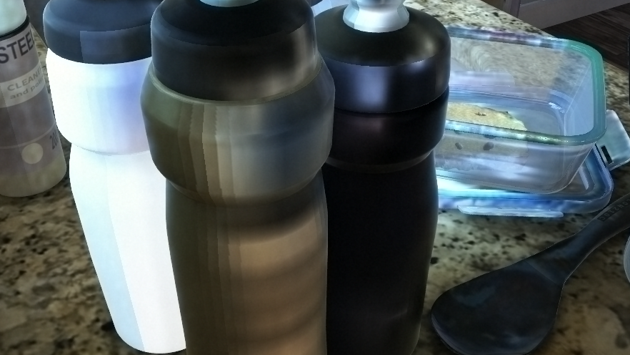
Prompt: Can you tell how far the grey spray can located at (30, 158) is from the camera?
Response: Maybe 53.9 centimetres.

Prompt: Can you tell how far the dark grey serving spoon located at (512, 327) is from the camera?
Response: Maybe 44.5 centimetres.

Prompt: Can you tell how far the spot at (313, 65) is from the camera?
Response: Maybe 26.1 centimetres.

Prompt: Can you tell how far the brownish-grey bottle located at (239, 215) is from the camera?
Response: Maybe 27.3 centimetres.

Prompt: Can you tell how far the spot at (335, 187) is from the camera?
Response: Maybe 33.6 centimetres.

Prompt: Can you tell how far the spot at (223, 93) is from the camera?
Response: Maybe 24.3 centimetres.

